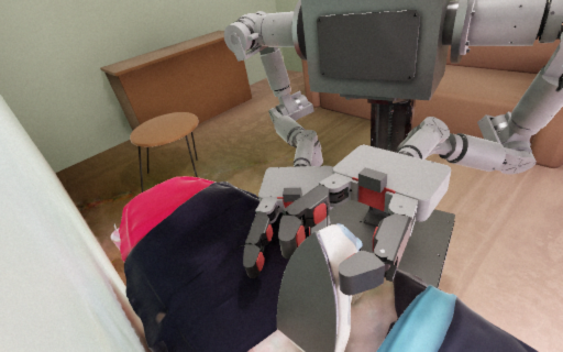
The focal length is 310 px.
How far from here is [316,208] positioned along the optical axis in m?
0.497

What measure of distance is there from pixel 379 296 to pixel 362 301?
3.6cm

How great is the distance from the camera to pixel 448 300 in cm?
53.4

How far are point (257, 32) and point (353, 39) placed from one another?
322mm

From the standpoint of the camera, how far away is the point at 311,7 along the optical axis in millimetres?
750

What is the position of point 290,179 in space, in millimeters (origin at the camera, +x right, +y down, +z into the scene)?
(23, 9, 766)

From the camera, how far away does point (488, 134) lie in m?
0.804

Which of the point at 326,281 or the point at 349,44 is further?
the point at 349,44

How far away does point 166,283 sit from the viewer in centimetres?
68.5

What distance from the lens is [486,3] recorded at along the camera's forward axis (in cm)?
62.6

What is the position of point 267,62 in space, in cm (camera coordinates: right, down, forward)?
(-4.6, -38.4, 104.7)

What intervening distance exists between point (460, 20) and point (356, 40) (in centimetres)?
21.2

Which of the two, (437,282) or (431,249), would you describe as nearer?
(437,282)

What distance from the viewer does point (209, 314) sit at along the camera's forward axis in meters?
0.610

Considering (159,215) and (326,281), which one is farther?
(159,215)

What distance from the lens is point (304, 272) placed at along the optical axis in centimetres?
43.7

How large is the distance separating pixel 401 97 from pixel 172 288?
27.22 inches
